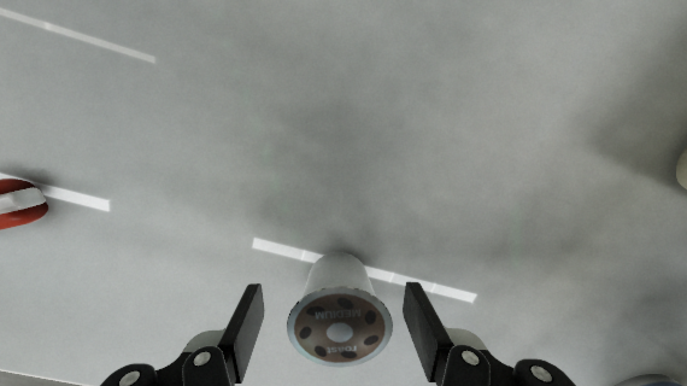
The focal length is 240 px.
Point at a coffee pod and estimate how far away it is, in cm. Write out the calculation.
Location: (338, 327)
Edges: (321, 364), (366, 271)
Apparent size = √((366 - 321)² + (364 - 271)²) = 103 px
True size ≈ 5.3 cm
Depth = focal length × true size / apparent size = 240 × 5.3 / 103 = 12.3 cm
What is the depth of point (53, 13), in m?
0.107
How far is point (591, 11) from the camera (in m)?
0.106
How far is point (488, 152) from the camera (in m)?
0.128
